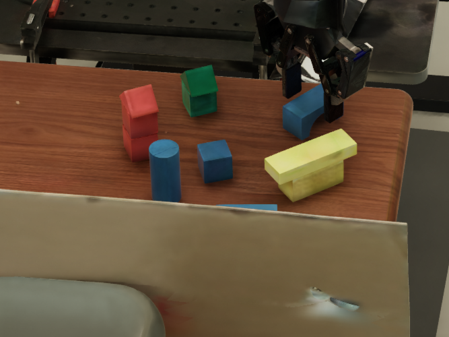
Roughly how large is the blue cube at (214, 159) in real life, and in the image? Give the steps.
True size ≈ 4.0 cm
Opposite edges: (211, 141), (218, 181)
Size in the image = sqrt((218 - 211)^2 + (181 - 141)^2) = 41 px
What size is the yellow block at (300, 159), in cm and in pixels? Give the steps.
True size ≈ 9.2 cm
Opposite edges: (268, 173), (352, 139)
Size in the image = sqrt((352 - 268)^2 + (173 - 139)^2) = 91 px
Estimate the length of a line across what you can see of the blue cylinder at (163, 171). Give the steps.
True size ≈ 2.9 cm
Opposite edges: (150, 172), (180, 170)
Size in the image = sqrt((180 - 150)^2 + (172 - 170)^2) = 30 px
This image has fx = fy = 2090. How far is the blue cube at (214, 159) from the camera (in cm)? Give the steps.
Depth = focal length * true size / size in the image = 2090 * 4.0 / 41 = 203.9 cm
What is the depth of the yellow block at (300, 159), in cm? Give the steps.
Depth = focal length * true size / size in the image = 2090 * 9.2 / 91 = 211.3 cm
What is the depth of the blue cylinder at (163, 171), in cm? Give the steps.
Depth = focal length * true size / size in the image = 2090 * 2.9 / 30 = 202.0 cm
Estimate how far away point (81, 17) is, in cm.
238.1
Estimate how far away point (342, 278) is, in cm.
186.4
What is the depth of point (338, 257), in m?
1.839
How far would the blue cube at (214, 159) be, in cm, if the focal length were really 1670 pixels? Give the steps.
Depth = focal length * true size / size in the image = 1670 * 4.0 / 41 = 162.9 cm
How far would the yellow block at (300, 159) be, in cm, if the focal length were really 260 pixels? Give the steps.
Depth = focal length * true size / size in the image = 260 * 9.2 / 91 = 26.3 cm
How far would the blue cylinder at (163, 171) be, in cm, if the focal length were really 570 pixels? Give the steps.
Depth = focal length * true size / size in the image = 570 * 2.9 / 30 = 55.1 cm
